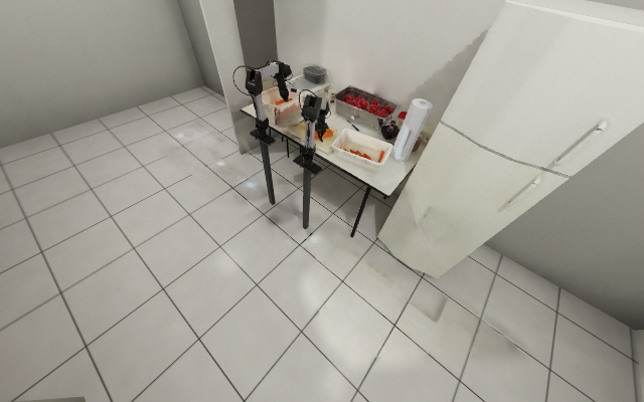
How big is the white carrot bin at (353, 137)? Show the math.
Actual size ≈ 40.0 cm
Opposite edges: (335, 140), (387, 159)
Size in pixels = sqrt((387 - 335)^2 + (159 - 140)^2) = 55 px
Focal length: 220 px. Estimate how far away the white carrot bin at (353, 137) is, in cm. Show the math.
Distance from the camera = focal length * actual size / size in pixels = 220 * 40.0 / 55 = 160.0 cm
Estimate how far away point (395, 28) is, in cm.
163.9
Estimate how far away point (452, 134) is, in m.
1.159
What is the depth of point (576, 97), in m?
0.787
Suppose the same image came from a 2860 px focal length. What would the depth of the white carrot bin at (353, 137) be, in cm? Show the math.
Distance from the camera = focal length * actual size / size in pixels = 2860 * 40.0 / 55 = 2080.0 cm
